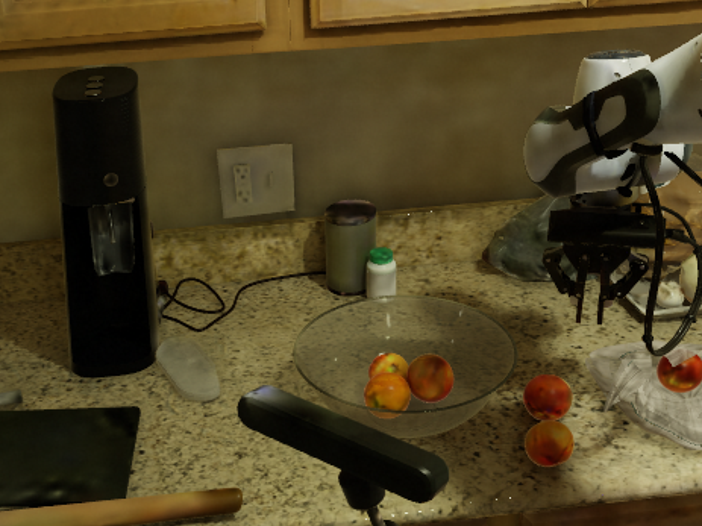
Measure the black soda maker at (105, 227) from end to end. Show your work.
True span ≈ 44.5 cm
Edge pixels: (95, 66), (116, 375)
Span in the image = √((116 − 95)² + (375 − 66)²) = 310 px
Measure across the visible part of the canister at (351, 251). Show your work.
True span ≈ 16.1 cm
Edge pixels: (351, 200), (351, 296)
Span in the image = 296 − 200 = 96 px
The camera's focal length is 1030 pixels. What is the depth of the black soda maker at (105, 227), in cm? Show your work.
Distance from the camera = focal length × true span / span in the image = 1030 × 44.5 / 310 = 147.9 cm
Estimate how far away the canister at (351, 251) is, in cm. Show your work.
Distance from the camera = focal length × true span / span in the image = 1030 × 16.1 / 96 = 172.7 cm
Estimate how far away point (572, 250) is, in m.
1.313
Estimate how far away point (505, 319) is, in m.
1.635
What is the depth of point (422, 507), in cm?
125.7
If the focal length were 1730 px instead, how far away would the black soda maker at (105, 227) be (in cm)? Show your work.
Distance from the camera = focal length × true span / span in the image = 1730 × 44.5 / 310 = 248.3 cm
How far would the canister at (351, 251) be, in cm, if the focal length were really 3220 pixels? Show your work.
Distance from the camera = focal length × true span / span in the image = 3220 × 16.1 / 96 = 540.0 cm
